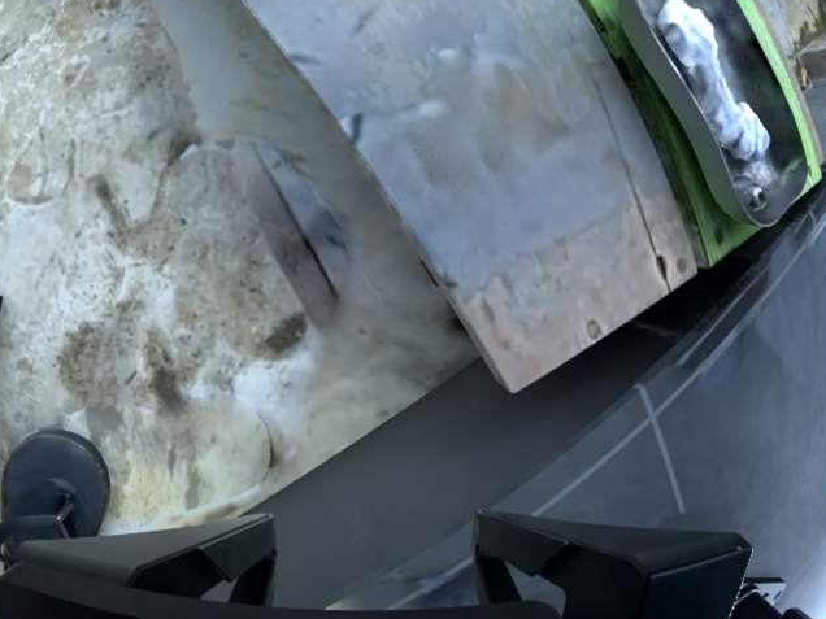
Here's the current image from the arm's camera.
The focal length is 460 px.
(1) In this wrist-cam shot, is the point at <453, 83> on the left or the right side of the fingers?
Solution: right
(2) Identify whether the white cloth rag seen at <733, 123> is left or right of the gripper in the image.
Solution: right
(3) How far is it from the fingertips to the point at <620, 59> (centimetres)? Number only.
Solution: 25.0
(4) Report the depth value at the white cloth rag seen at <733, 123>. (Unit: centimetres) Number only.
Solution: 17.4
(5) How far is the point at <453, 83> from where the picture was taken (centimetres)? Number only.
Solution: 18.2
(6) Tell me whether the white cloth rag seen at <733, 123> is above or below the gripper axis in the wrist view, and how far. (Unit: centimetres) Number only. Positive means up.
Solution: +16.7
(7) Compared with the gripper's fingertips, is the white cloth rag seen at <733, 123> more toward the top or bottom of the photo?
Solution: top
